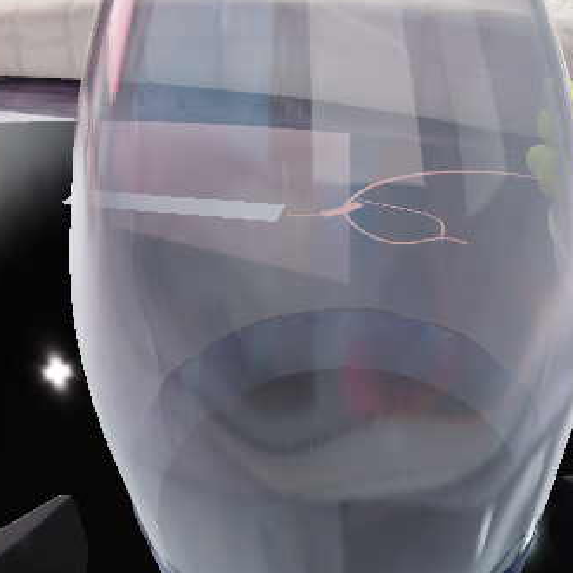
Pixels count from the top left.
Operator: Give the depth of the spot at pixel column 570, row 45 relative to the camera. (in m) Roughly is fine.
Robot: about 1.16 meters
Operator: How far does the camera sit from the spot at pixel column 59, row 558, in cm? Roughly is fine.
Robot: about 10 centimeters
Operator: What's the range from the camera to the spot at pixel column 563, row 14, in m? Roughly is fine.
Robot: about 1.17 meters
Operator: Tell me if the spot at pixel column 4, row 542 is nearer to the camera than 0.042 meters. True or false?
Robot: false
